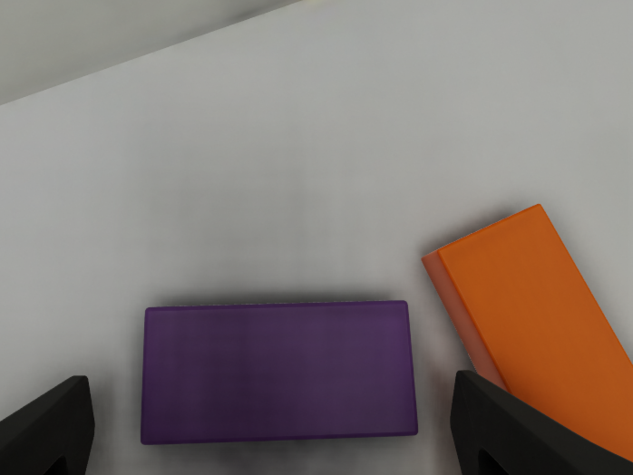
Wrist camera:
Operator: Is the spot at pixel column 215, row 53 left or right of the gripper, and by how much? Give it in inches.
Robot: Left: 0.6 inches
Operator: Is the spot at pixel column 480, row 130 left or right of the gripper, and by how much? Give it in inches.
Robot: Right: 2.2 inches
Operator: Is the spot at pixel column 316, row 41 left or right of the gripper, and by how much? Give it in inches.
Robot: Right: 0.5 inches
Operator: how far ahead of the gripper tips is the spot at pixel column 316, row 41 along its axis
Give it in inches.
Robot: 2.7 inches
Operator: By how much should the gripper move forward to bring its tips level with the spot at pixel column 480, row 130? Give it in inches.
Robot: 2.1 inches
Operator: With 4.4 inches more along my pointing direction, would I still be short of the spot at pixel column 215, row 53? Return a boolean.
Robot: False
